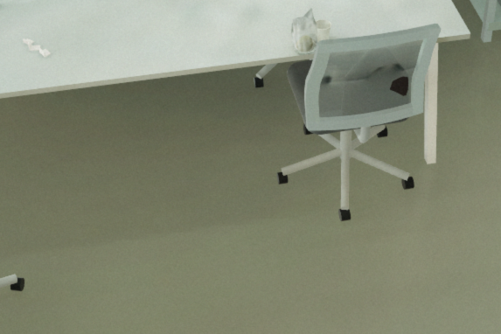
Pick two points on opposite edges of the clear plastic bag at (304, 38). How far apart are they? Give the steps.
Actual span ~ 15.3 cm
Endpoints: (304, 15), (304, 53)
Apparent span = 53 - 15 = 38 px
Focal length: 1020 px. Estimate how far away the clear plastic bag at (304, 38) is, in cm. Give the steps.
Distance from the camera = focal length * actual span / apparent span = 1020 * 15.3 / 38 = 410.7 cm
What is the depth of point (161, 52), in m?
3.947
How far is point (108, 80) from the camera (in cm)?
382.7
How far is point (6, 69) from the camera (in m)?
3.889
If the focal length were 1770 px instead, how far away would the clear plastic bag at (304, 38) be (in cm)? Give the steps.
Distance from the camera = focal length * actual span / apparent span = 1770 * 15.3 / 38 = 712.7 cm
